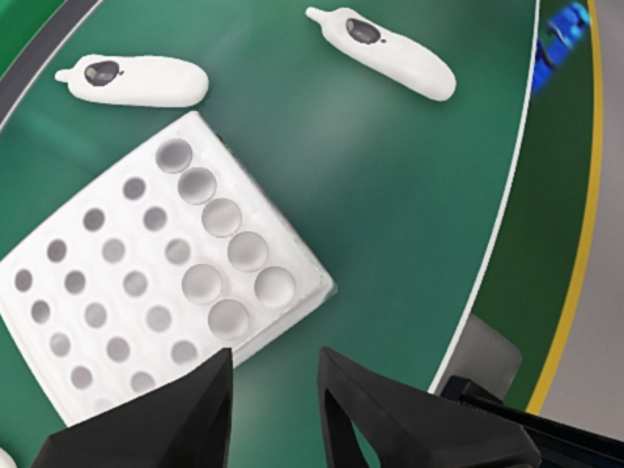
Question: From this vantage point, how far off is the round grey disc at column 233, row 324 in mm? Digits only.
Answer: 168

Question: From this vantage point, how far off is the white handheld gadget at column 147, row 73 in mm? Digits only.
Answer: 204

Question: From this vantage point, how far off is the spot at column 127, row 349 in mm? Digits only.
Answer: 160

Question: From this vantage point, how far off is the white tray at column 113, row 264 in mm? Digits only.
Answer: 167

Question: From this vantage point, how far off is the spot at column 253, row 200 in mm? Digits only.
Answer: 184

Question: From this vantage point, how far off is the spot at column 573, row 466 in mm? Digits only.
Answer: 329

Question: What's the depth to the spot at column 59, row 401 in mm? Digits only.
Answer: 148

